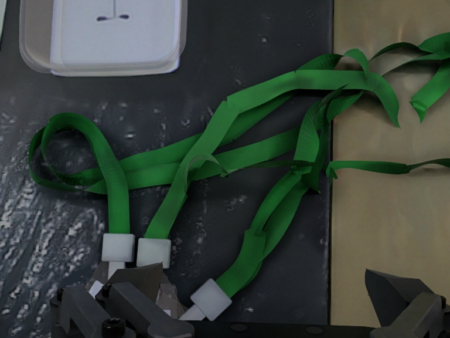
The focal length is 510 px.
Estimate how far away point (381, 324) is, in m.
0.19
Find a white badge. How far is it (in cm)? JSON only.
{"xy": [204, 303], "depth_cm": 33.0}
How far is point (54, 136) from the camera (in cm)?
37.6
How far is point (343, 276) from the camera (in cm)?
34.9
